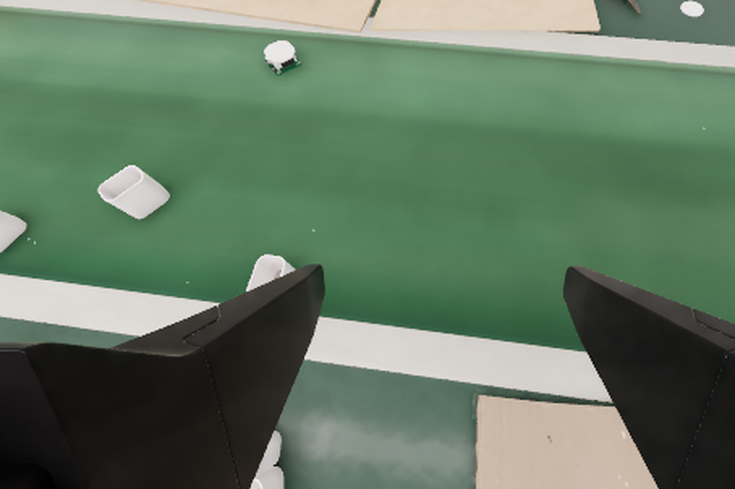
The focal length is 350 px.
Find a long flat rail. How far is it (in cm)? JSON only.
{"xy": [463, 366], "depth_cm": 32.4}
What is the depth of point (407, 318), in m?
0.344
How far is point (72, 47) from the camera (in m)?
0.501
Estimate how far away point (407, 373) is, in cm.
32.2
